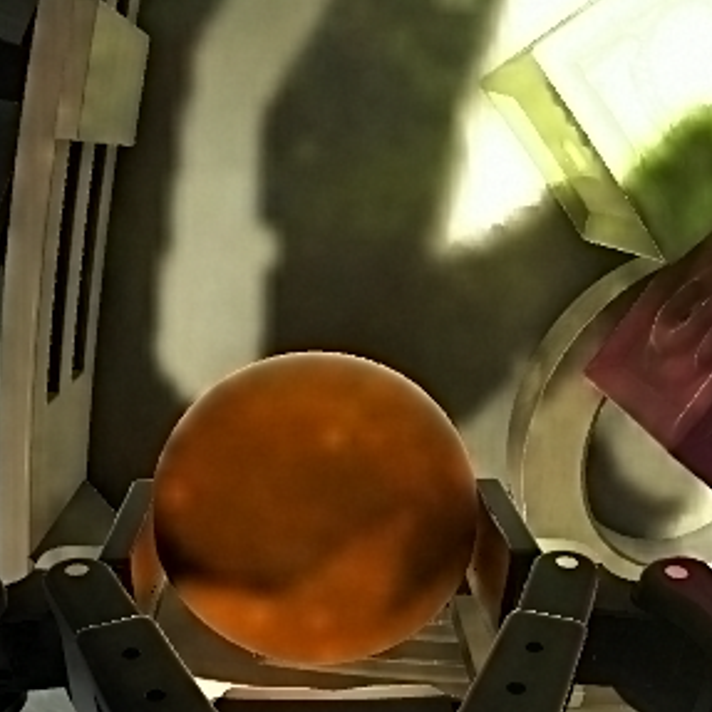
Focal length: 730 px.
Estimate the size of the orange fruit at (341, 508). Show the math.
True span ≈ 6.4 cm
Endpoints: (153, 508), (478, 508)
Span in the image = 478 - 153 = 325 px
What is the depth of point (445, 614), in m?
0.205
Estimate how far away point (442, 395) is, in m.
0.197
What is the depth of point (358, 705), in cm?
8.4
